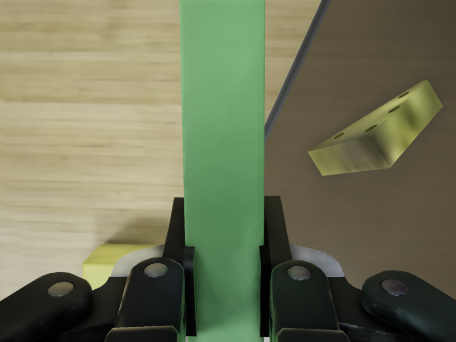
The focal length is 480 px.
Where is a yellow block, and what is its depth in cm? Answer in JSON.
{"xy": [377, 128], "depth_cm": 25.9}
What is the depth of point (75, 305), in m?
0.093
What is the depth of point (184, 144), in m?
0.113
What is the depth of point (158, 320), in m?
0.088
